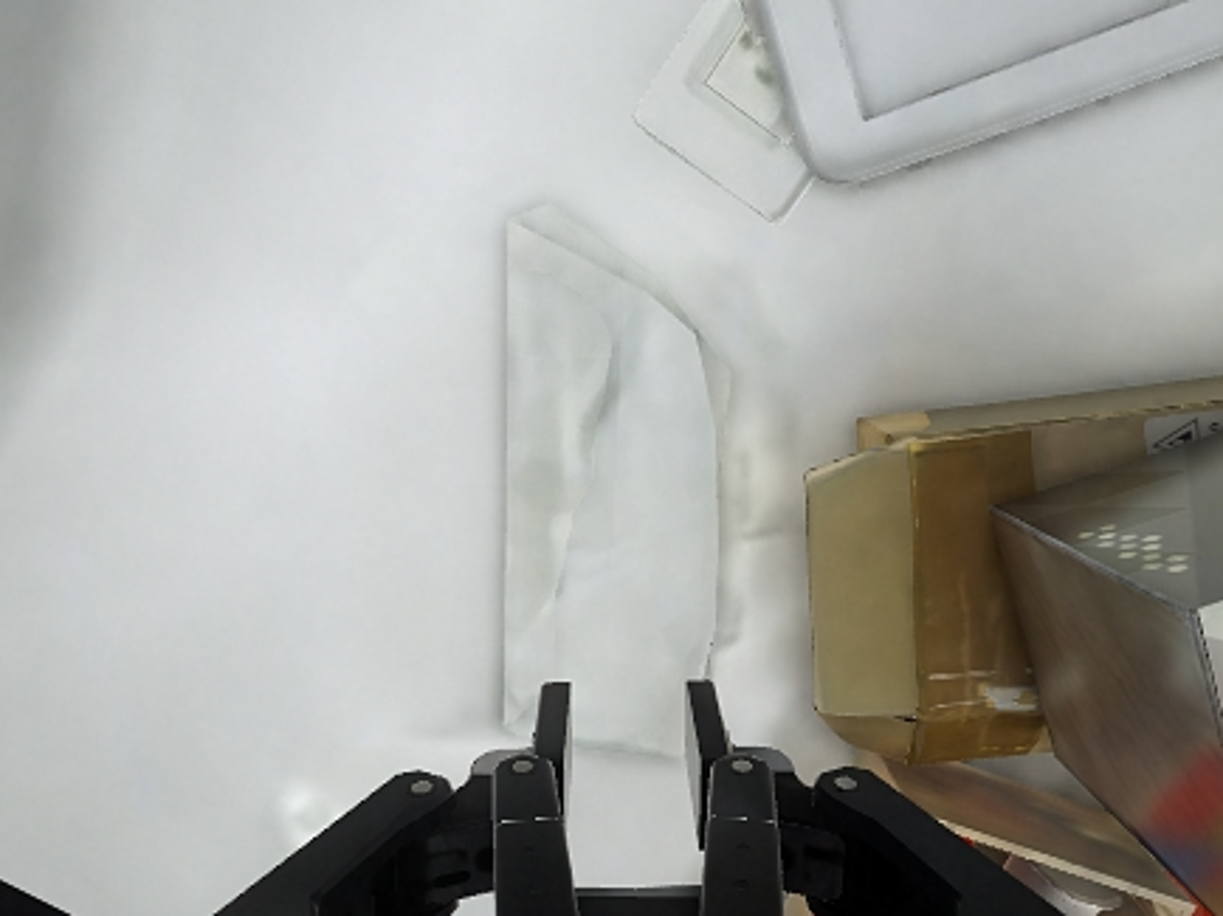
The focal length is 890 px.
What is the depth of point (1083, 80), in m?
0.34
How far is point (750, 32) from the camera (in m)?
0.34
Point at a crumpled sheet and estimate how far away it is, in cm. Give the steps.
Position in the image: (652, 539)
Edges: (616, 752), (620, 251)
Size in the image = √((620 - 616)² + (752 - 251)²) = 501 px
Actual size ≈ 22.1 cm
Depth = focal length · actual size / size in the image = 890 · 22.1 / 501 = 39.3 cm
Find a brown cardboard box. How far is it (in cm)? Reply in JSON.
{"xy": [936, 556], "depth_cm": 34.2}
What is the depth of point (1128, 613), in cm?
24.5
